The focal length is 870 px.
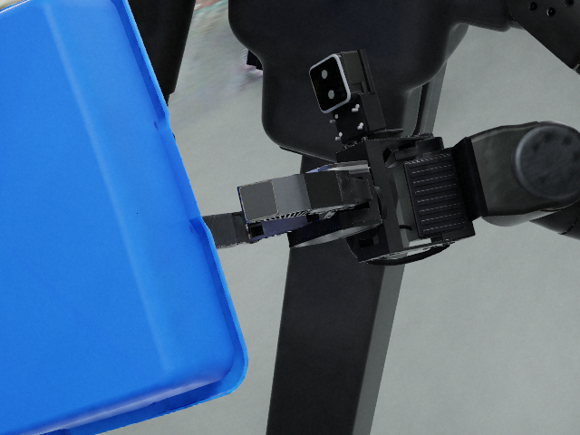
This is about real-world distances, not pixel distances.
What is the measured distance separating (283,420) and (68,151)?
3.171ft

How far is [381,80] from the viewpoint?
3.103 feet

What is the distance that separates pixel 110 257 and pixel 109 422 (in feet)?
0.498

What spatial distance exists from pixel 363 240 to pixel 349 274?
544 mm

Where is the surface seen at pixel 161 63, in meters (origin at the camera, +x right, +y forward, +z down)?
(-0.157, 1.065, -0.188)

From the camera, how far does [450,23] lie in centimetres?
90.5

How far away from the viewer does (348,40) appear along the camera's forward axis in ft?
3.046

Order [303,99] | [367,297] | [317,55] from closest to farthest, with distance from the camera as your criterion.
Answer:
[317,55] < [303,99] < [367,297]

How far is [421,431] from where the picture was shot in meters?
2.435

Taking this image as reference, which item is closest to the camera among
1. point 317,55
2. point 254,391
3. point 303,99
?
point 317,55

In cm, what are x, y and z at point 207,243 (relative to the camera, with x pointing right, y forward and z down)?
(-6.0, 63.0, 1.9)

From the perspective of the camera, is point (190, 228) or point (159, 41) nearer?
point (190, 228)

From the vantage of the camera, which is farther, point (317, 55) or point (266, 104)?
point (266, 104)

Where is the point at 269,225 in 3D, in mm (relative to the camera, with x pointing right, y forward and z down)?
(-17, 711, 6)

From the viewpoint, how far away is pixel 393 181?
1.185m

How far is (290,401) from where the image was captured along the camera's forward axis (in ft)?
4.672

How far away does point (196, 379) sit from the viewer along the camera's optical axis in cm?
59.2

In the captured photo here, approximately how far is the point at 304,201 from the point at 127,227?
0.395 ft

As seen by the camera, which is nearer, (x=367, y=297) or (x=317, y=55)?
(x=317, y=55)

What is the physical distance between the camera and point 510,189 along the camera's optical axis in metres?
0.702

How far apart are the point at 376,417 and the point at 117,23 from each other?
2003mm

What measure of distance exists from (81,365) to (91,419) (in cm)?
8.3

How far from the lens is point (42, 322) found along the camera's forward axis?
0.580m
